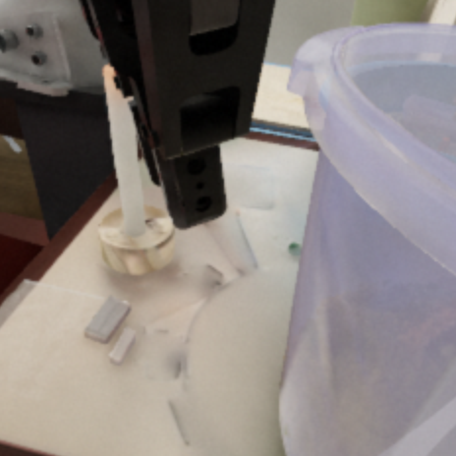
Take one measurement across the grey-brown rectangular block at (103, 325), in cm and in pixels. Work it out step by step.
Physical size ≈ 3.1 cm
Edges: (93, 340), (121, 300)
Size in pixels = sqrt((121 - 93)^2 + (340 - 300)^2) = 49 px
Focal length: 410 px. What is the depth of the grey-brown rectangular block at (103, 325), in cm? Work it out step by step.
Distance from the camera = focal length * physical size / size in pixels = 410 * 3.1 / 49 = 25.9 cm
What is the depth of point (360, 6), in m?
1.194
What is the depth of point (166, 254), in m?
0.295
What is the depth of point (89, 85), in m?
0.514
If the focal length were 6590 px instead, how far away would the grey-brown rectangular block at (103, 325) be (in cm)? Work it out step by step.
Distance from the camera = focal length * physical size / size in pixels = 6590 * 3.1 / 49 = 416.9 cm
